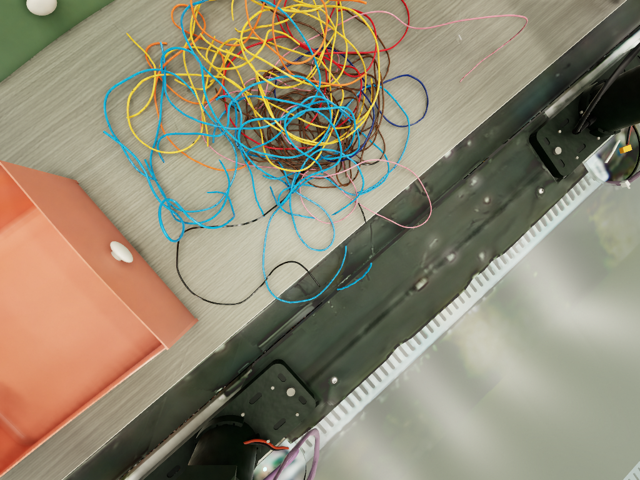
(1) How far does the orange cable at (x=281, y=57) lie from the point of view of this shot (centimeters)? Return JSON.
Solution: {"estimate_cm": 23.4}
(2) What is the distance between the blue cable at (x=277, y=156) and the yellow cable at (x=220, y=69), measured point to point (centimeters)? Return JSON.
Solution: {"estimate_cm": 9.8}
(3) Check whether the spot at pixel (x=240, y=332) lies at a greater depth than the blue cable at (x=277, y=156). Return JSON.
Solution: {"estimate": true}
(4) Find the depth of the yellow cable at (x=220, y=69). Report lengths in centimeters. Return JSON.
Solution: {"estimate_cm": 23.6}
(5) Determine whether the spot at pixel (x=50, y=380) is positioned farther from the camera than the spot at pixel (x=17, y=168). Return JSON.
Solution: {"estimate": true}
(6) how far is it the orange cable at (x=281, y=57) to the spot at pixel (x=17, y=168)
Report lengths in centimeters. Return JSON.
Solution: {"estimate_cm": 23.6}
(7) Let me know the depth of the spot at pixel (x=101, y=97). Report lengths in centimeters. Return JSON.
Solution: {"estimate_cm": 24.9}
